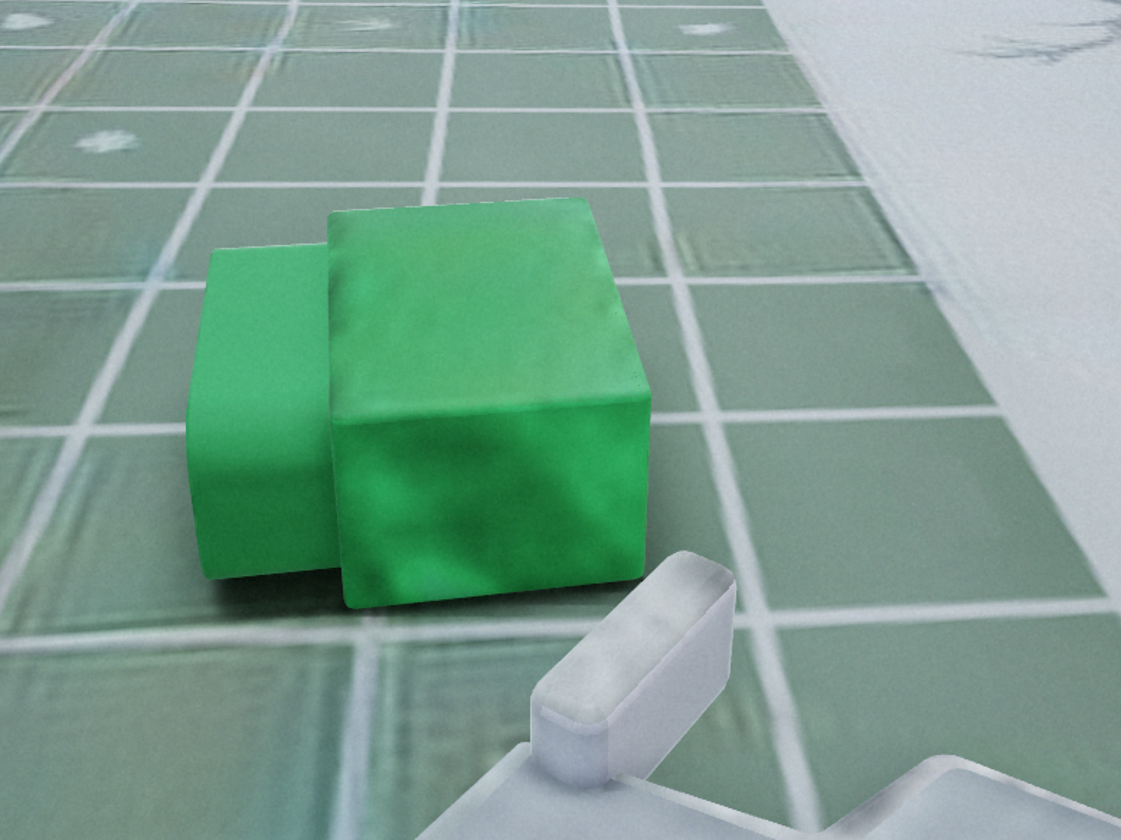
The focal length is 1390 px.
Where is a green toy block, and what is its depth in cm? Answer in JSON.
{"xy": [463, 479], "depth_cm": 17.2}
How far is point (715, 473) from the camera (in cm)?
20.9
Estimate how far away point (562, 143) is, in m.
0.33
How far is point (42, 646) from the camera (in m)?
0.17
